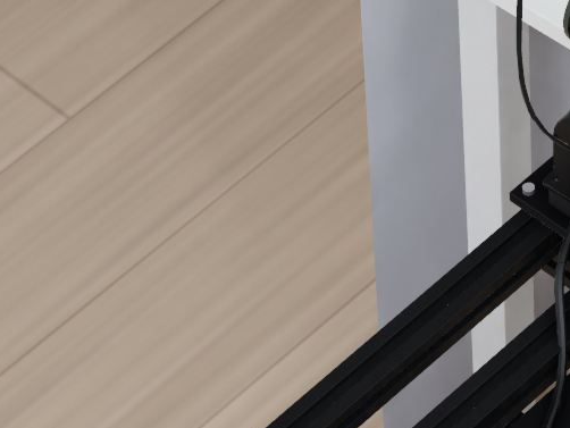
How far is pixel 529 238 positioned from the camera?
2.413 m

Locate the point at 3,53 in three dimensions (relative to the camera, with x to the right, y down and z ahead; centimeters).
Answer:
(-28.9, -16.5, 363.6)

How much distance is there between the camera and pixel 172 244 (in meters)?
3.458

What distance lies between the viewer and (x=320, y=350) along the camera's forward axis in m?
3.363

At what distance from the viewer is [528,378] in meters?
2.338

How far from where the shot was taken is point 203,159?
3.526 m

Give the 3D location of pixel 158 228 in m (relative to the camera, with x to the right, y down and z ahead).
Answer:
(-0.125, 0.015, 3.472)

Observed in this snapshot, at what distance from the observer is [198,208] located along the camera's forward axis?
3.486 m

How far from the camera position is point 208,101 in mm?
3575

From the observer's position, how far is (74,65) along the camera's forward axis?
11.874ft

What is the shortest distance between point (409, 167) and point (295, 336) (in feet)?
1.544

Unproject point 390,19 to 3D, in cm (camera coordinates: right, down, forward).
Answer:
(8.3, -15.3, 278.7)

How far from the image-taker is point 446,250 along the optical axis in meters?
3.076

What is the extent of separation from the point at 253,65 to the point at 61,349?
400mm

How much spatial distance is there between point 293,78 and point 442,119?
65.9 cm
